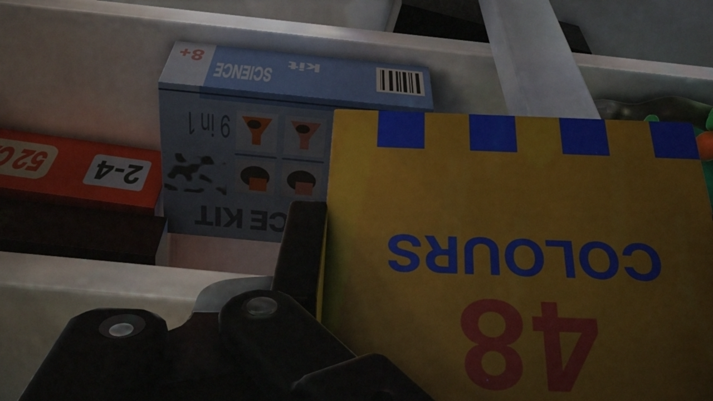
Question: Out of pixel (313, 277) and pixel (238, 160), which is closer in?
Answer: Pixel (313, 277).

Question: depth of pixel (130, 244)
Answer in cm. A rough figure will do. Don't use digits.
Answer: Fifty-eight centimetres.

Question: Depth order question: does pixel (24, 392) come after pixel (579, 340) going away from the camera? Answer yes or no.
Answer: No.

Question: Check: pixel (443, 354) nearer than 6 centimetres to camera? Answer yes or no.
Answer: No.

